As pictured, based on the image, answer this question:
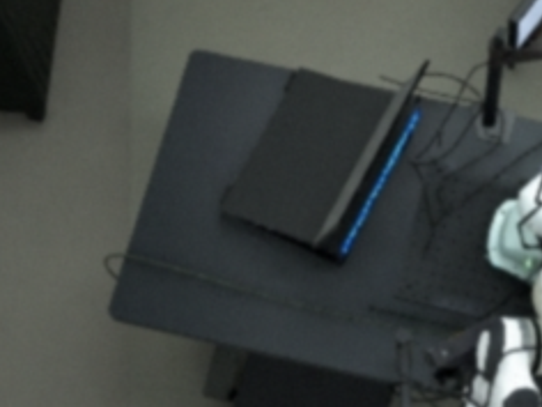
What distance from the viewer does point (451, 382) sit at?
267.3 cm

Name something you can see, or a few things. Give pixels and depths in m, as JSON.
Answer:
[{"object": "laptop", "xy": [281, 189], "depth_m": 2.905}]

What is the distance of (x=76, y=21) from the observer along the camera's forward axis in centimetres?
404.5

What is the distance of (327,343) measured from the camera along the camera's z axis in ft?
9.408

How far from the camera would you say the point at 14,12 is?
363.1cm

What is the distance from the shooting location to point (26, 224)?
12.604ft

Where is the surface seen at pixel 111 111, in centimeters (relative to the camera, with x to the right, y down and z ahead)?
(-41.6, -24.0, 393.7)

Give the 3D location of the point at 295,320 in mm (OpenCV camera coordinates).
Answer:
(47, 229, 2891)

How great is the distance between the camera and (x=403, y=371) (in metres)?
2.660

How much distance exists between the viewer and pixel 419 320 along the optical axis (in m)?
2.867

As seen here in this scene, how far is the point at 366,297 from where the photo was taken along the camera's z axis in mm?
2894
